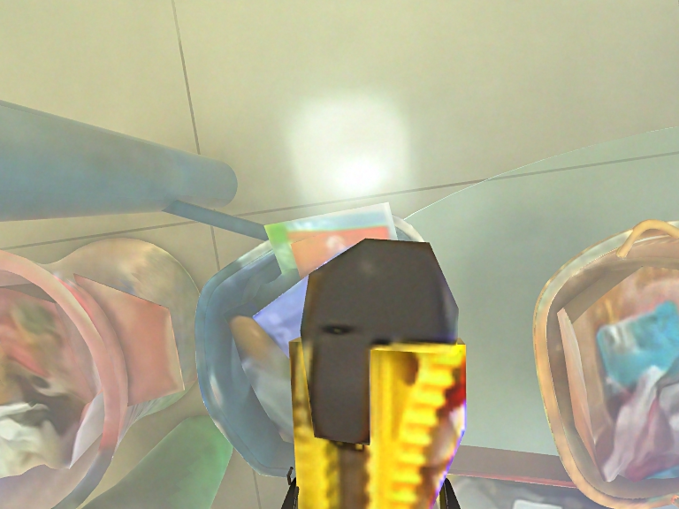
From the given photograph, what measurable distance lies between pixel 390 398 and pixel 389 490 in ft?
0.063

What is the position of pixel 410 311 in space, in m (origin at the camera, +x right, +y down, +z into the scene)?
(0.014, 0.011, 0.095)

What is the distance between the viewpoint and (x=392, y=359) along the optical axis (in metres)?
0.100

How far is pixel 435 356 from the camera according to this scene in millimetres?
98

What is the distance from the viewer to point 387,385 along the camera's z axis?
3.94 inches

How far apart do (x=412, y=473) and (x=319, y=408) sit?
0.023 metres

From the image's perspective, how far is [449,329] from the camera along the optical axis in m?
0.094

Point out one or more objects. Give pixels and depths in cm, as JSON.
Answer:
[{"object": "yellow utility knife", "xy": [398, 453], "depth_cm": 10.1}]

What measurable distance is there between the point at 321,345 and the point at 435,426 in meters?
0.028

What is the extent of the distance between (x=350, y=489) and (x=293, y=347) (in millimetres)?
32

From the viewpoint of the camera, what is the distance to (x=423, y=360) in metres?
0.099

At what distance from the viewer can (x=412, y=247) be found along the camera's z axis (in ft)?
0.310

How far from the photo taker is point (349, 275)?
97 millimetres

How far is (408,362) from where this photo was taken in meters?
0.099

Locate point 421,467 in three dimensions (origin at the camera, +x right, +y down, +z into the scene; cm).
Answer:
(1.7, 4.3, 10.0)
